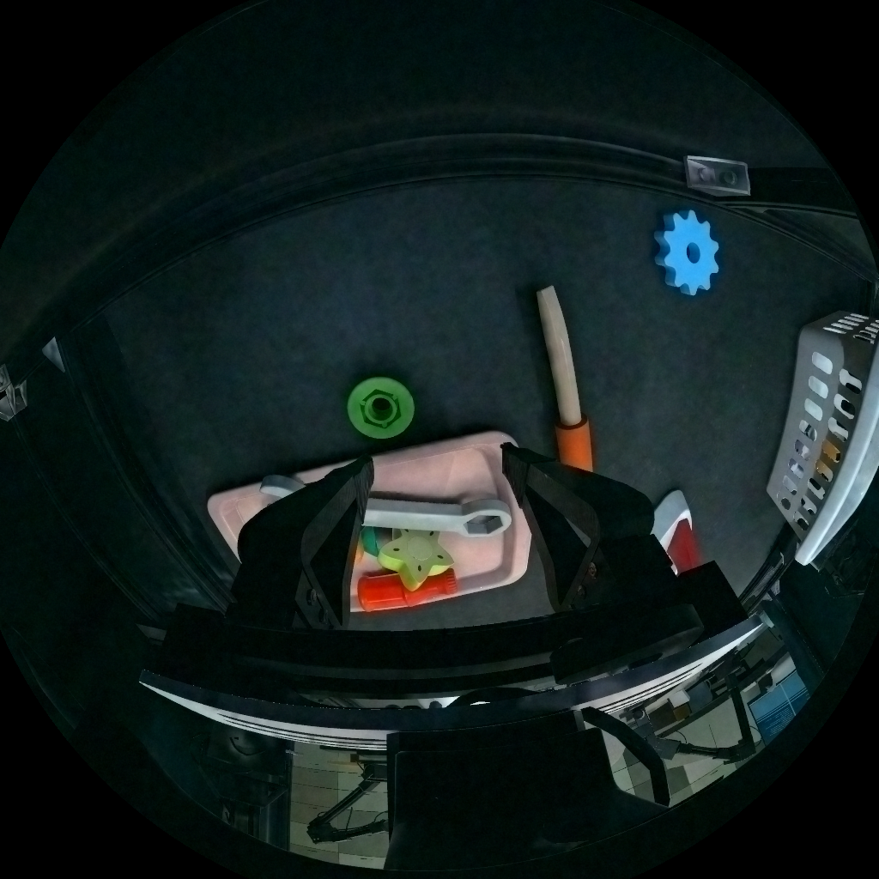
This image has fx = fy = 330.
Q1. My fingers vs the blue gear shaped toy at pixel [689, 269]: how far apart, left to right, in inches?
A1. right by 6.0 inches

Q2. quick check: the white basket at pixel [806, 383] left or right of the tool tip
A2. right

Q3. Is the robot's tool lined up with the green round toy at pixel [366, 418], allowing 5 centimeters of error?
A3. yes

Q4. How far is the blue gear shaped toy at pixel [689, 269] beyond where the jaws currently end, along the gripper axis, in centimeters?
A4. 4.0 centimeters

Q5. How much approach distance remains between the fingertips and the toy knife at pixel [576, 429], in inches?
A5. 0.8 inches

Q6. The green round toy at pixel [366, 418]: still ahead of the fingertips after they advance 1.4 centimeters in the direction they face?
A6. yes

